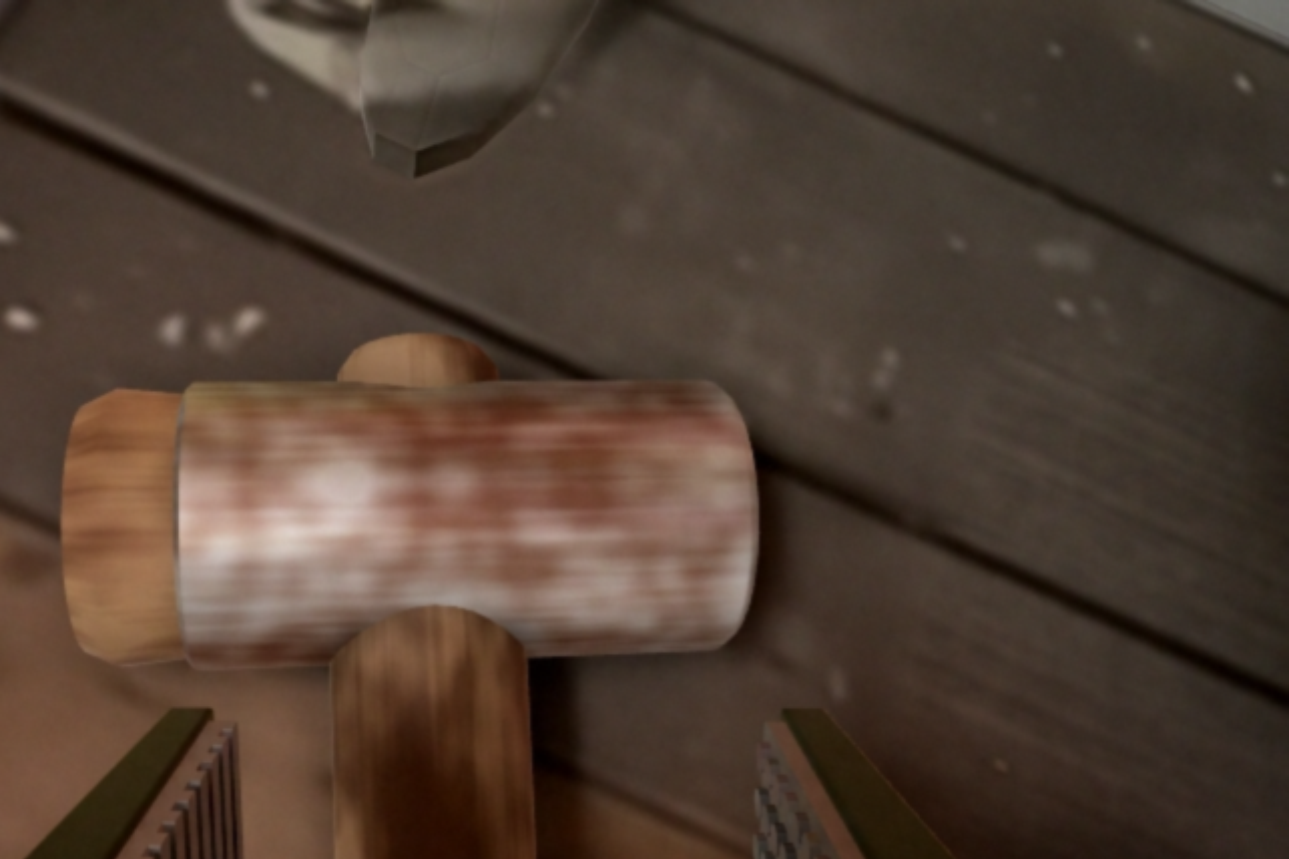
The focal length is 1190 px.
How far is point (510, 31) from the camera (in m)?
0.231
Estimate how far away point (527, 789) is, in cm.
18.3
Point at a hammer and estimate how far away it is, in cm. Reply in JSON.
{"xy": [203, 506], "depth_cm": 17.2}
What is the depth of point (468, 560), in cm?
17.8
